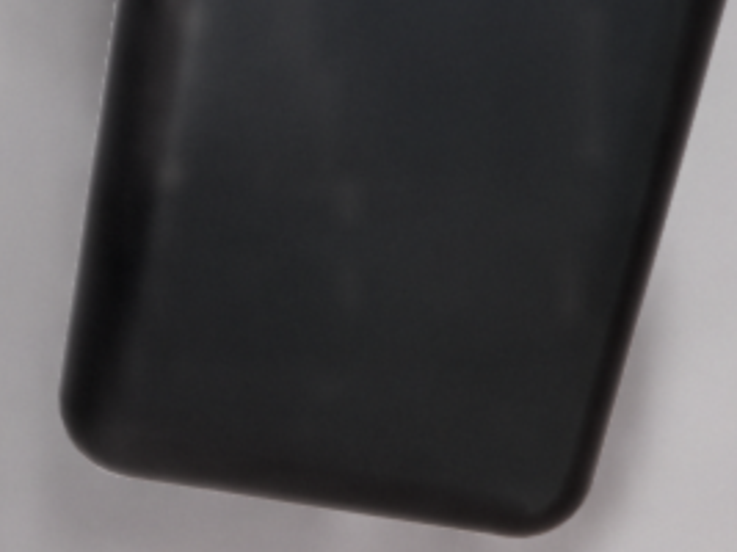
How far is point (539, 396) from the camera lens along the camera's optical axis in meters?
0.101

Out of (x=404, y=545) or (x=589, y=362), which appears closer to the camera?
(x=589, y=362)

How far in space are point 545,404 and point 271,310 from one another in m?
0.020

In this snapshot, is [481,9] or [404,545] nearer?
[481,9]

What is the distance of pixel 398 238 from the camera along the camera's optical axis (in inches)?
3.80

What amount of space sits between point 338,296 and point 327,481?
1.4 centimetres

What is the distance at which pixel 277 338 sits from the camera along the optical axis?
9.8 centimetres

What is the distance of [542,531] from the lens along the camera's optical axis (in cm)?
10.6

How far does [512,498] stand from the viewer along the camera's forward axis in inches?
4.07

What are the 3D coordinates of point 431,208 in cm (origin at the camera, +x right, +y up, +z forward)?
(0.4, 0.4, 9.6)

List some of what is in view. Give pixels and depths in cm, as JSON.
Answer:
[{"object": "power brick", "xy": [387, 59], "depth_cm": 9.2}]

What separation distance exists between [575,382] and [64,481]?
0.116m

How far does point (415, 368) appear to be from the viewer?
3.92 inches

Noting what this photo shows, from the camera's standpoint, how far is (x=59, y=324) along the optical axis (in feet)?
0.634

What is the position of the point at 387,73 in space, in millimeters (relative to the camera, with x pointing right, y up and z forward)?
(1, 13, 93)

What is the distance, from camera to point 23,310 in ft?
0.631

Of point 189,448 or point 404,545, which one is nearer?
point 189,448
